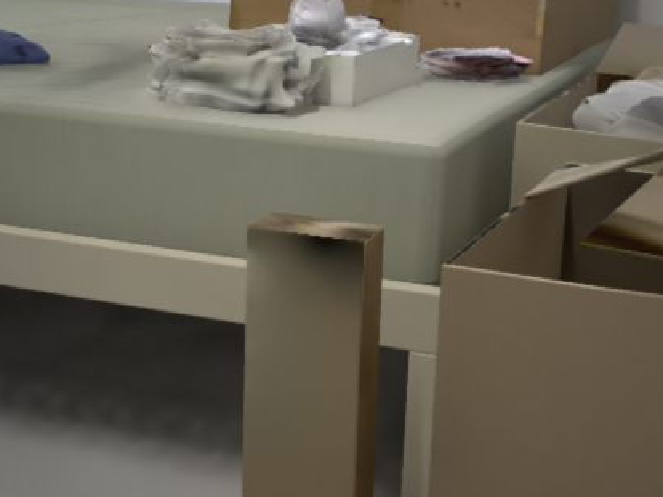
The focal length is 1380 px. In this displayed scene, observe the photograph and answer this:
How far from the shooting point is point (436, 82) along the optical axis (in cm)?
205.7

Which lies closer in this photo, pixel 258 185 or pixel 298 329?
pixel 298 329

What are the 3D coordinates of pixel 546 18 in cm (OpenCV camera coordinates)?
(32.9, -35.1, 213.3)

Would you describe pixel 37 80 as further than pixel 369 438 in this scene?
Yes

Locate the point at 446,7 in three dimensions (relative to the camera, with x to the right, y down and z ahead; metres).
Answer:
(0.178, -0.376, 2.172)

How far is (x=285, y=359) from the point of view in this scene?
147.5cm

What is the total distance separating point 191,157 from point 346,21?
0.384 metres

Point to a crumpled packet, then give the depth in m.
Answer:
(486, 71), 2.036 m

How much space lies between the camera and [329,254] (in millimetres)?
1426

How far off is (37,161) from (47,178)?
26 mm

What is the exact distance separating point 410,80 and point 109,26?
736 mm

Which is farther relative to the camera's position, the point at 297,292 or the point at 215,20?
the point at 215,20

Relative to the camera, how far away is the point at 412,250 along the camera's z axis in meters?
1.631

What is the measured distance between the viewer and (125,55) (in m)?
2.166

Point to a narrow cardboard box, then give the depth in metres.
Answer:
(321, 476), 1.495 metres

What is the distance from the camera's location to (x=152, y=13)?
2.740 m

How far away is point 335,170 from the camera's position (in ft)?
5.399

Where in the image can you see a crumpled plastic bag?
[276,74]

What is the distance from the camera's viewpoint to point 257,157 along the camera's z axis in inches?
66.11

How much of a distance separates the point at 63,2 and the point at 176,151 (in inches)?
51.40
